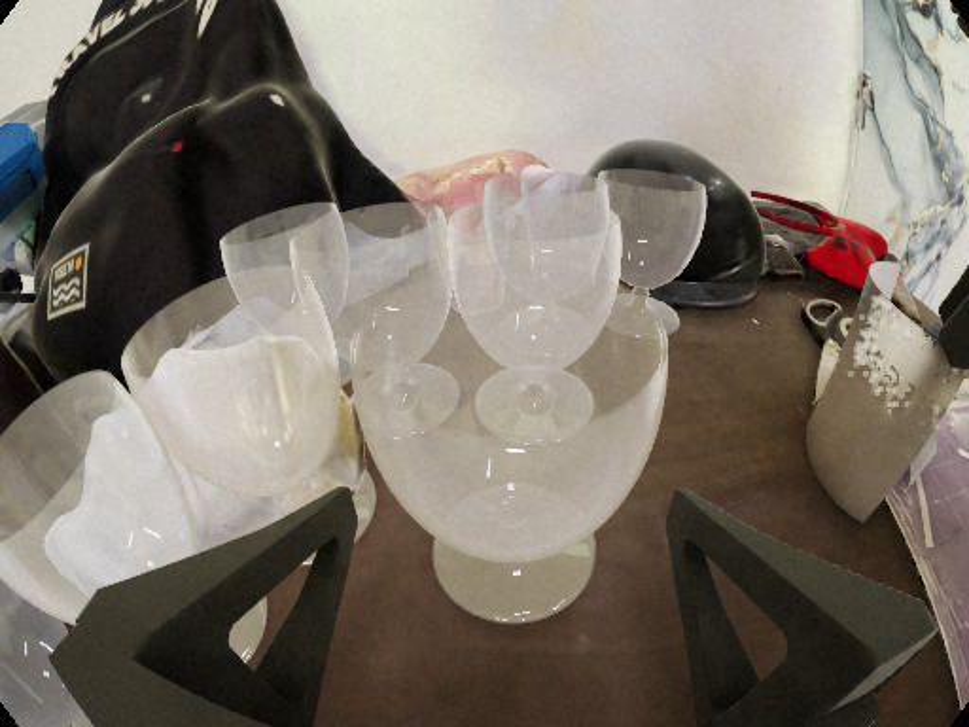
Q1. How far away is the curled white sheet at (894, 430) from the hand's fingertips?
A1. Approximately 16.7 centimeters.

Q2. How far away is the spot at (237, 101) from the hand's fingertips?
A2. Approximately 33.2 centimeters.

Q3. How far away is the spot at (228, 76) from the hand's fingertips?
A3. Approximately 39.7 centimeters.

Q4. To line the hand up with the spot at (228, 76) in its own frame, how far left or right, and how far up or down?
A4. Left by 24.7 centimeters, up by 21.2 centimeters.

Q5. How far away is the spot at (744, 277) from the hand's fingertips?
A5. Approximately 33.5 centimeters.

